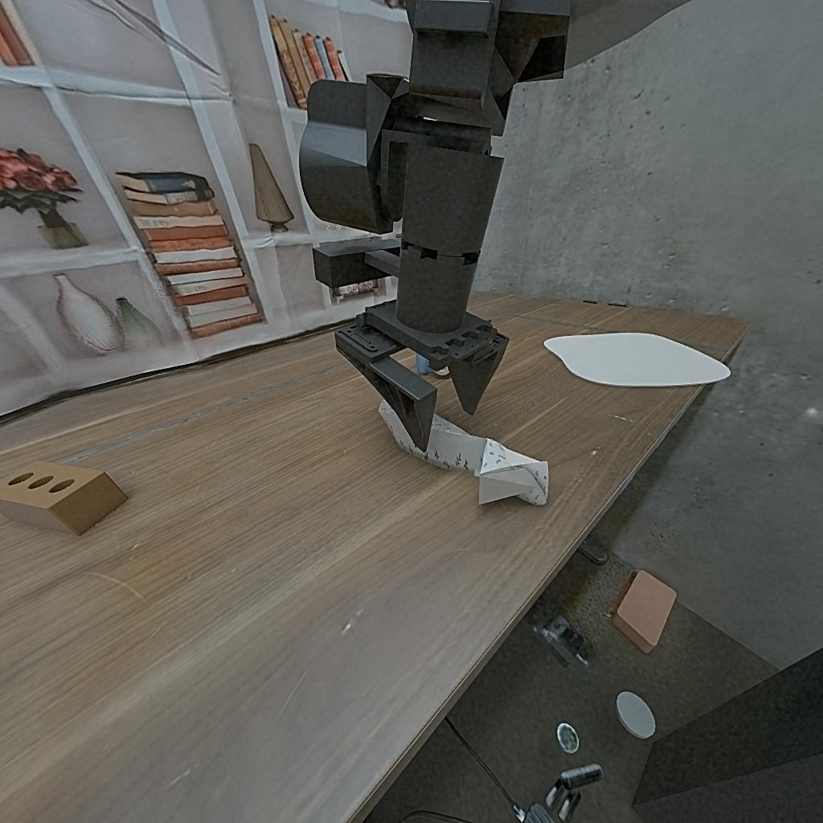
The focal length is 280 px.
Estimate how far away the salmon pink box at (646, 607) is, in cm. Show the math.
True size ≈ 21.3 cm
Endpoints: (629, 638), (661, 581)
Size in pixels = √((661 - 629)² + (638 - 581)²) = 65 px
Distance from the camera = focal length · true size / size in pixels = 280 · 21.3 / 65 = 91.8 cm
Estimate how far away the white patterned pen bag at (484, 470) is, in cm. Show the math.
True size ≈ 16.7 cm
Endpoints: (390, 431), (547, 497)
Size in pixels = √((547 - 390)² + (497 - 431)²) = 170 px
Distance from the camera = focal length · true size / size in pixels = 280 · 16.7 / 170 = 27.5 cm
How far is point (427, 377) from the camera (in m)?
0.481
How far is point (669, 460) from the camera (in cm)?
79.0
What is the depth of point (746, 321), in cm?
58.0
